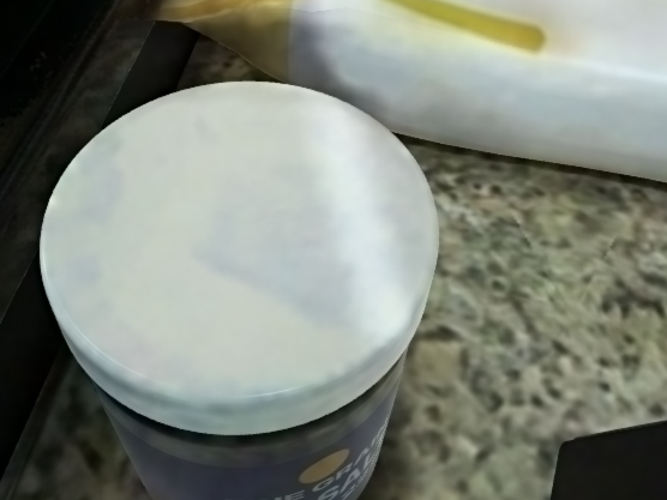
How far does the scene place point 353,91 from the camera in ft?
0.698

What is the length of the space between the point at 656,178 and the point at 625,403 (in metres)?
0.072

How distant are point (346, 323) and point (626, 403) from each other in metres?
0.119

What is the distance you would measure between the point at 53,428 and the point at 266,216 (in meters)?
0.101

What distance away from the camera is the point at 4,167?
143 mm

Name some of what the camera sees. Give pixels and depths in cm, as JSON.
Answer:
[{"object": "white plastic package", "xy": [664, 54], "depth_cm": 19.0}]

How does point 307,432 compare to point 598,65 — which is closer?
point 307,432

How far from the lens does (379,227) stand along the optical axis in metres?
0.110

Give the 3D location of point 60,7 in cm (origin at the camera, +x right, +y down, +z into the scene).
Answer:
(-7.4, -6.5, 17.6)

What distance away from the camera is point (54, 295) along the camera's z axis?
0.325 ft

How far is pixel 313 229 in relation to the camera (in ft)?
0.358

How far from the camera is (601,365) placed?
0.637 ft

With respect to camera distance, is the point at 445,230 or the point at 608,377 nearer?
the point at 608,377

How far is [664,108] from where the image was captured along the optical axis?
0.193m

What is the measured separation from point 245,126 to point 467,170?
0.415 ft

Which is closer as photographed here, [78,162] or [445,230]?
[78,162]

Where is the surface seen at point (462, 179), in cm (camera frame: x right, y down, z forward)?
(4.2, -2.4, 23.1)

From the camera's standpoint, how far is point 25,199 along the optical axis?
0.149m
